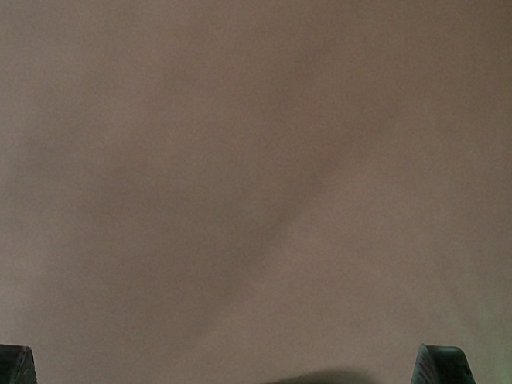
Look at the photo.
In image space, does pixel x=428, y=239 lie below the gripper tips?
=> No.
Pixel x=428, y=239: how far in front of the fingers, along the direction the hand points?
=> Estimated 0.200 m.
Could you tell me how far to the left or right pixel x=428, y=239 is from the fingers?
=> From here, 0.114 m right.
